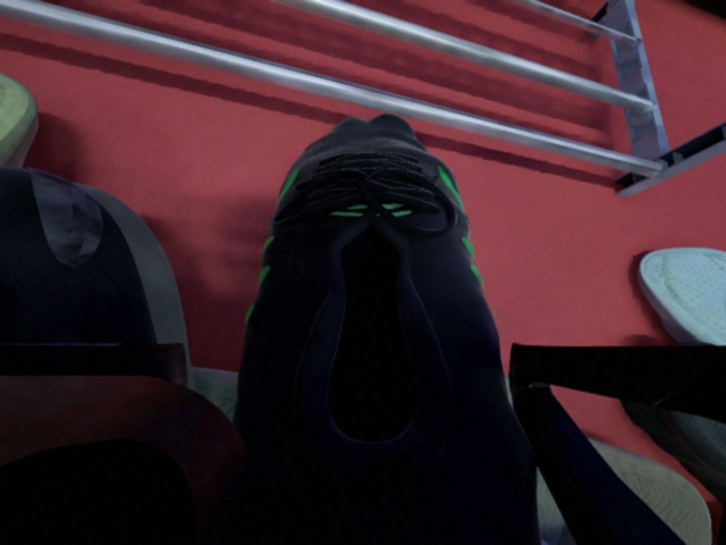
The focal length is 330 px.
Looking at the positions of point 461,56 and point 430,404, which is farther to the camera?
point 461,56

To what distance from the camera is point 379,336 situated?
124mm

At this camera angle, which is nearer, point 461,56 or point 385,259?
point 385,259

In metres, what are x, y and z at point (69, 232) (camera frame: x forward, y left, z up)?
(0.104, 0.093, 0.013)

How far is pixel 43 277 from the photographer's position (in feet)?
0.313

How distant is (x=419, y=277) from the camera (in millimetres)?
95

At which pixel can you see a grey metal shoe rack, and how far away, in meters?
(632, 59), 0.324 meters

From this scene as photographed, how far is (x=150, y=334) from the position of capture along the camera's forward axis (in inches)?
4.49

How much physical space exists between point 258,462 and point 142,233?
4.51 inches

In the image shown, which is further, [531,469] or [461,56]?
[461,56]

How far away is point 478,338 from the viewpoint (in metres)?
0.085

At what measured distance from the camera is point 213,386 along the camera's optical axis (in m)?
0.142

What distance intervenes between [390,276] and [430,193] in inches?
1.39

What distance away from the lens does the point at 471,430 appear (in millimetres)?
68

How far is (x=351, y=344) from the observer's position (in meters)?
0.122

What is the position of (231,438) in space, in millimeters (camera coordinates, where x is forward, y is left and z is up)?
(18, 7, -9)

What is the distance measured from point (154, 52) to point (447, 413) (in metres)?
0.247
